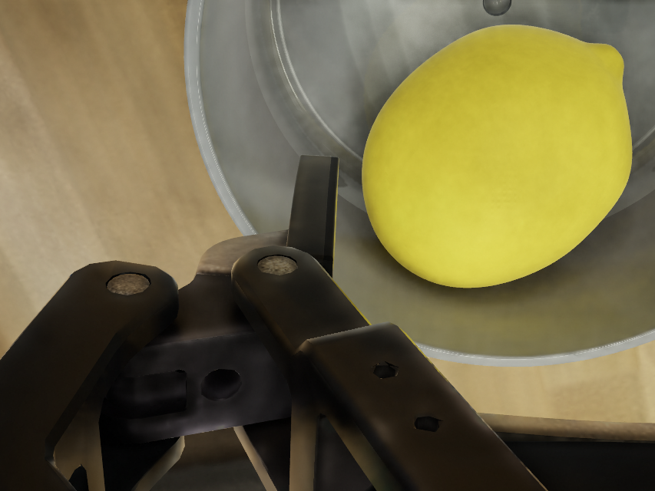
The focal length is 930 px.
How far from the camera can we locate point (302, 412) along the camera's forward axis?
0.102 metres

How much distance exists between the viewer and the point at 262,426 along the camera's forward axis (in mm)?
126

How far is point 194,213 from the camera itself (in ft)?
0.809

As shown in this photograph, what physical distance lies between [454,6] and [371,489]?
148mm

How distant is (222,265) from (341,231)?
8.2cm

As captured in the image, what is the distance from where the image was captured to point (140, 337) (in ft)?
0.358

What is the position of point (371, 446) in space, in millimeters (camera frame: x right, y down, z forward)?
(4, 19, 86)

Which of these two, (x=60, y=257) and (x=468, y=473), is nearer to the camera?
(x=468, y=473)

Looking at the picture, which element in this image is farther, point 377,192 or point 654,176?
point 654,176

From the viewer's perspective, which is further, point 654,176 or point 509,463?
point 654,176

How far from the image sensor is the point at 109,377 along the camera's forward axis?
4.03 inches

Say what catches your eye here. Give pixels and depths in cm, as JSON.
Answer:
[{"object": "toy lemon", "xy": [435, 172], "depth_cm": 18.3}]

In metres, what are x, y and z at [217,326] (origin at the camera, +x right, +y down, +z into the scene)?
(-0.014, 0.010, 0.118)

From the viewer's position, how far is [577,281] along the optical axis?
8.23 inches

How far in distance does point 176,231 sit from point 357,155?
0.054 metres

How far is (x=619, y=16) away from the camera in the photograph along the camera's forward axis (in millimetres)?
213

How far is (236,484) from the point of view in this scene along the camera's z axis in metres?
0.270

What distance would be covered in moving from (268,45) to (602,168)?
0.084 meters
